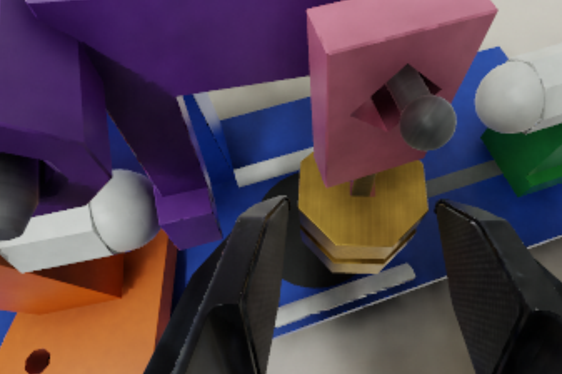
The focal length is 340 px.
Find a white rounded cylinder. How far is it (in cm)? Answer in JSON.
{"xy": [554, 84], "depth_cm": 9.5}
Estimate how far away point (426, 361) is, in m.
0.14
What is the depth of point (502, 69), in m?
0.10
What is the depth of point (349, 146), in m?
0.07
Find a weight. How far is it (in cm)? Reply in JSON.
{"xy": [374, 264], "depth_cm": 10.1}
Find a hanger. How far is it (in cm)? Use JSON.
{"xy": [367, 124], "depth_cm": 6.1}
